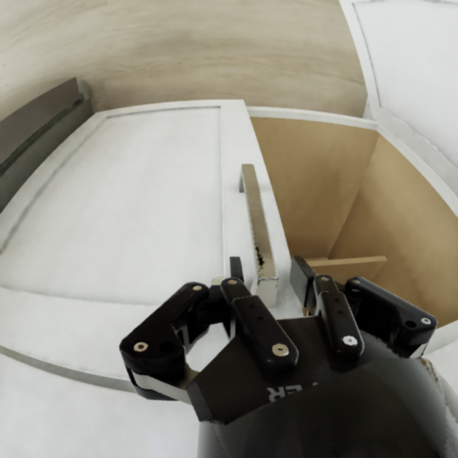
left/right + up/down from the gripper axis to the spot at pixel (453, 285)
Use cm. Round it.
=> Move 42 cm right and 12 cm down.
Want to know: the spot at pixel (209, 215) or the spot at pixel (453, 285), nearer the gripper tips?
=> The closer one is the spot at pixel (209, 215).
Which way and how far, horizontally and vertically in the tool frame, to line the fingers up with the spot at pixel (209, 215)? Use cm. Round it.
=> It's 4 cm left and 2 cm up.
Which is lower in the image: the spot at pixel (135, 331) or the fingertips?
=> In the image, the spot at pixel (135, 331) appears lower than the fingertips.
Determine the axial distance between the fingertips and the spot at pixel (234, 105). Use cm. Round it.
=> Close to 38 cm.
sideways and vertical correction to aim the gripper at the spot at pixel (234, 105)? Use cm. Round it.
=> Move 1 cm left and 21 cm up.
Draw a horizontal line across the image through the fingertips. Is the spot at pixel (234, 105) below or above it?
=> The spot at pixel (234, 105) appears above the fingertips in the image.
